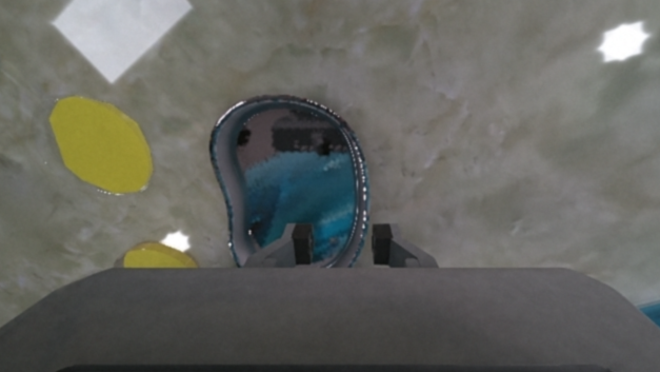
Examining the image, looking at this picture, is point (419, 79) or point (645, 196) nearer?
point (419, 79)

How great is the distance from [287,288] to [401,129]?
16.3cm

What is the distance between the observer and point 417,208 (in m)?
0.24

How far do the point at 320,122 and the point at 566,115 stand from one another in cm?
20.2

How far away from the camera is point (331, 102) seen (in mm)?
202

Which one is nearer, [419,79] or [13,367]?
[13,367]

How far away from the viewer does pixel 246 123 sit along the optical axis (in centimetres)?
21.2

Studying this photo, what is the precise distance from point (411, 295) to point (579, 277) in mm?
65

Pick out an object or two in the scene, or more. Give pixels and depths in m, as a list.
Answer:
- clear culture dish (185, 259): 0.265 m

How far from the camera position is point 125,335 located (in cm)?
7.6

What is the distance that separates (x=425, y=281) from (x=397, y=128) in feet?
0.48

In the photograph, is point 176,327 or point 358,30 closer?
point 176,327

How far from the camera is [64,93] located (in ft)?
0.70

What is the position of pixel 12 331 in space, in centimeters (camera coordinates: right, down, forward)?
(-8.8, 4.1, 7.6)

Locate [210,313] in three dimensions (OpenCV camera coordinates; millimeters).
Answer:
(-37, 40, 81)

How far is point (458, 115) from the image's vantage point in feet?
0.65

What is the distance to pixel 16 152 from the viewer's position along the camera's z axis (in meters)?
0.24

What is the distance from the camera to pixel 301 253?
13.6cm
